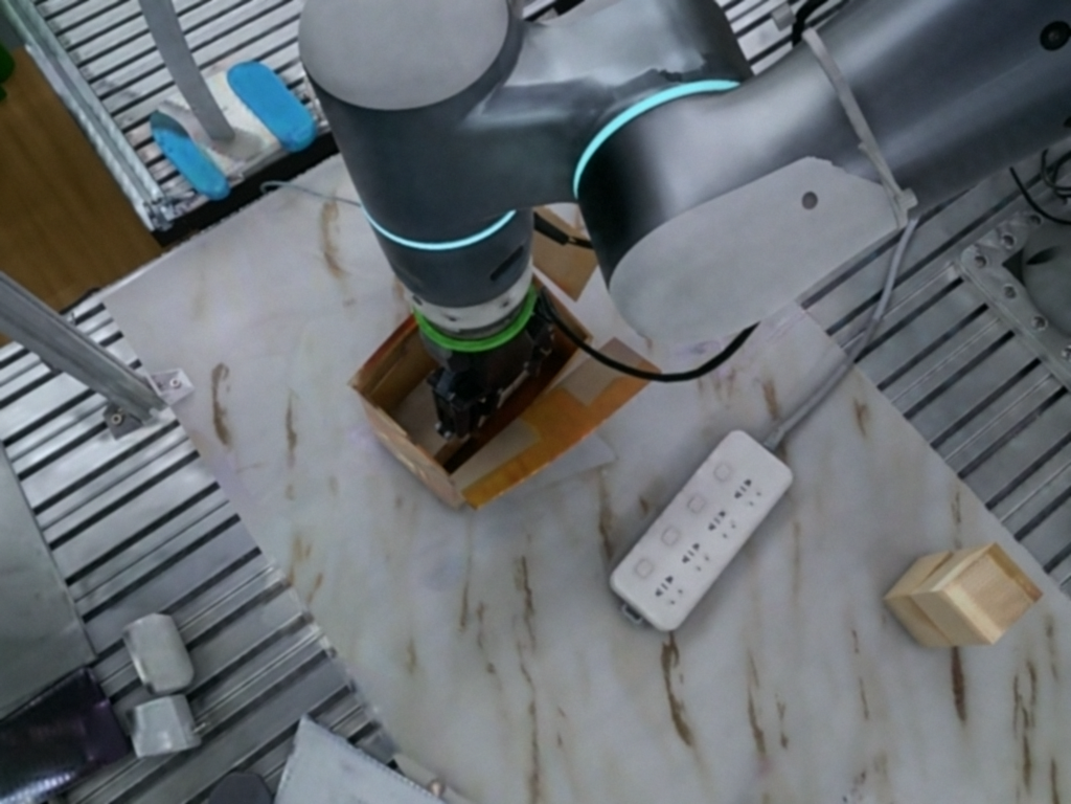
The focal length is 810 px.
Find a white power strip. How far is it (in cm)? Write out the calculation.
Position in the image: (700, 551)
Endpoints: (673, 499), (737, 552)
Apparent size = sqrt((737 - 673)**2 + (552 - 499)**2) = 83 px
Actual size ~ 7.8 cm
Depth = focal length * actual size / apparent size = 810 * 7.8 / 83 = 76.1 cm
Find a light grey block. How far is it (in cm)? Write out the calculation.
Position in the image: (171, 715)
Endpoints: (162, 698), (177, 750)
Apparent size = sqrt((177 - 162)**2 + (750 - 698)**2) = 54 px
Actual size ~ 4.6 cm
Depth = focal length * actual size / apparent size = 810 * 4.6 / 54 = 69.0 cm
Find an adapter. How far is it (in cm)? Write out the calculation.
Position in the image: (146, 640)
Endpoints: (142, 617), (175, 690)
Apparent size = sqrt((175 - 142)**2 + (690 - 617)**2) = 80 px
Actual size ~ 7.2 cm
Depth = focal length * actual size / apparent size = 810 * 7.2 / 80 = 72.9 cm
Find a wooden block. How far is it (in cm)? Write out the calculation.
Position in the image: (994, 579)
Endpoints: (940, 629), (1014, 561)
Apparent size = sqrt((1014 - 940)**2 + (629 - 561)**2) = 100 px
Actual size ~ 8.8 cm
Depth = focal length * actual size / apparent size = 810 * 8.8 / 100 = 71.3 cm
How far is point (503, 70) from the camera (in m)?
0.36
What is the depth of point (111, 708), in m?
0.74
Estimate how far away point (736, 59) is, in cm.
37.3
